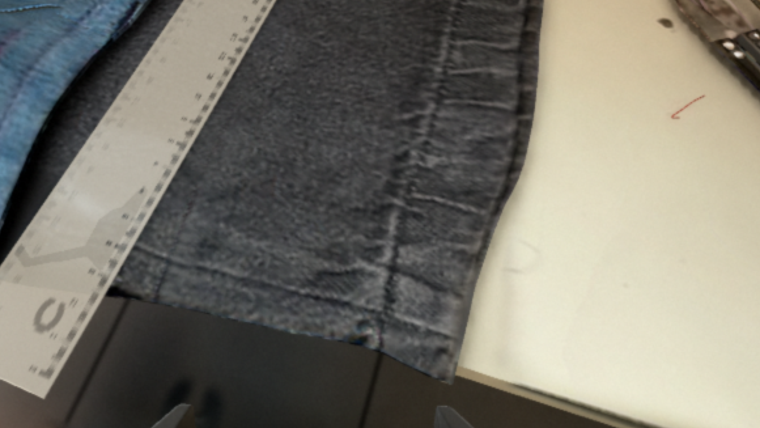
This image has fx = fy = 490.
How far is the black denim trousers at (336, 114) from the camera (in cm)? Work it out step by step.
True size ≈ 11.0 cm
Edges: (226, 86), (524, 162)
Size in pixels = sqrt((524 - 226)^2 + (162 - 86)^2) = 308 px
Depth = focal length * true size / size in pixels = 490 * 11.0 / 308 = 17.5 cm
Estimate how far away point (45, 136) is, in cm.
16.8
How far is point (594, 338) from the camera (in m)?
0.150
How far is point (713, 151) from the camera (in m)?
0.179
